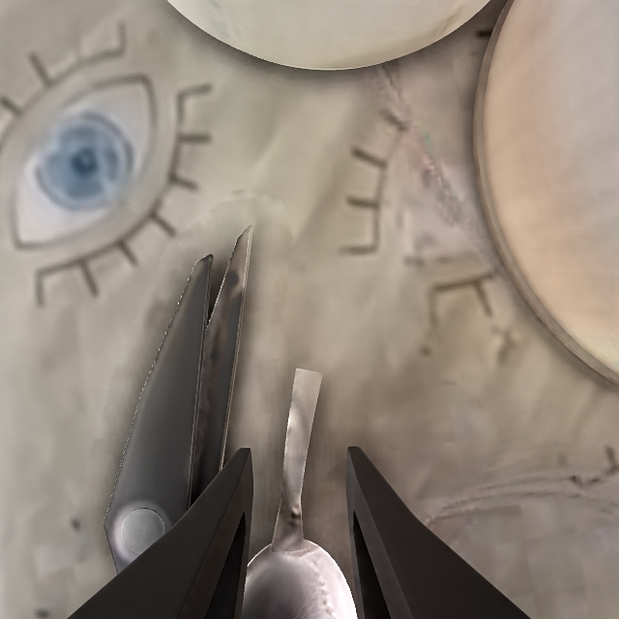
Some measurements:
<question>Check whether the distance from the camera to the black scissors at (x=189, y=392) exceeds 2 inches.
1. No
2. Yes</question>
<answer>2. Yes</answer>
<question>In this image, is the spot at (x=103, y=280) over 9 inches away from the camera?
1. Yes
2. No</question>
<answer>2. No</answer>
<question>From the camera, how far is the spot at (x=264, y=585)?
1. 9 inches
2. 3 inches
3. 6 inches
4. 4 inches</question>
<answer>4. 4 inches</answer>
<question>depth from camera for the spot at (x=595, y=486)
1. 5 inches
2. 3 inches</question>
<answer>1. 5 inches</answer>
